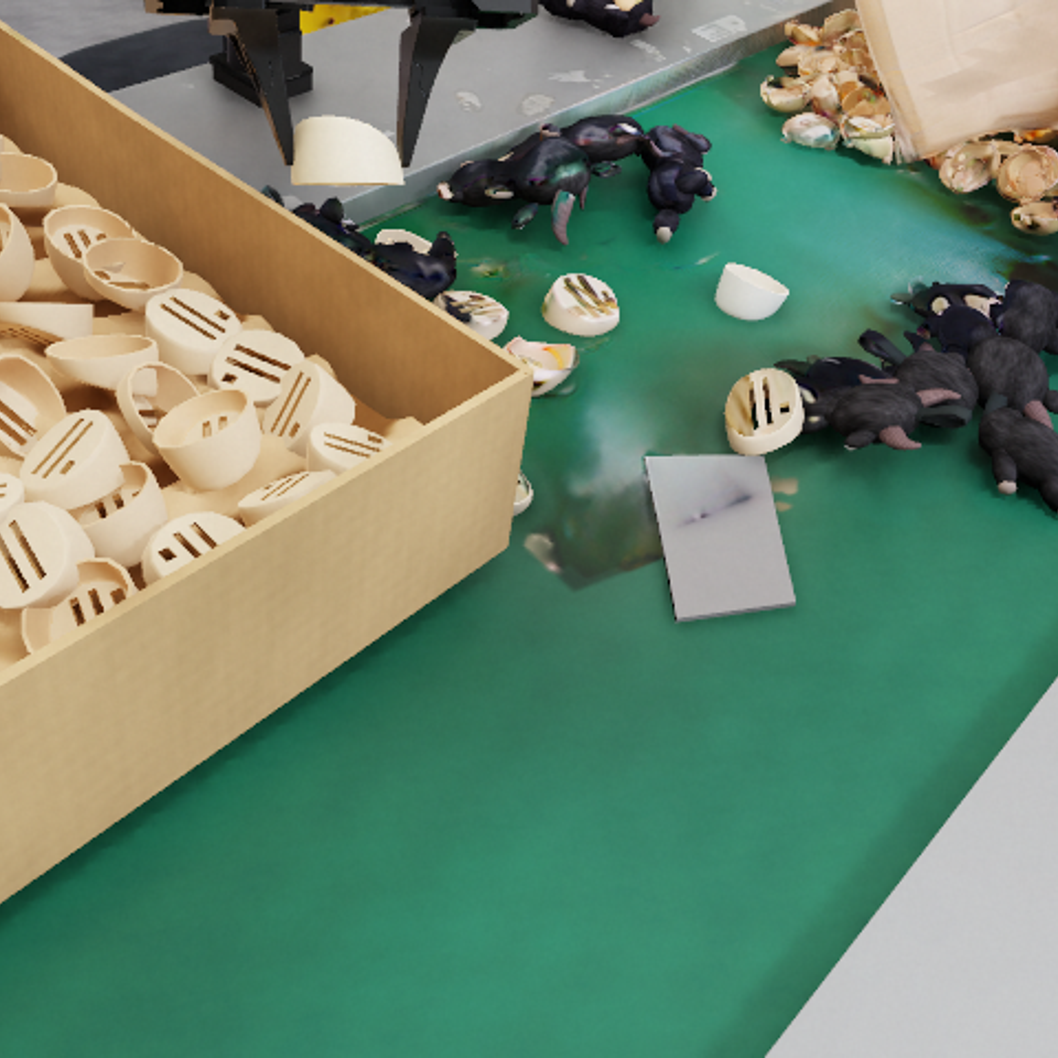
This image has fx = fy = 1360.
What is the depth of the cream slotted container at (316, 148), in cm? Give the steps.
Physical span ≈ 4.9 cm
Edge pixels: (295, 150), (396, 150)
Apparent span = 396 − 295 = 101 px
Distance from the camera = focal length × physical span ÷ apparent span = 1360 × 4.9 ÷ 101 = 66.0 cm
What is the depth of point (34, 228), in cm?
88.1
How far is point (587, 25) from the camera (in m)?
1.401
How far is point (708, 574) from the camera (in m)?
0.874
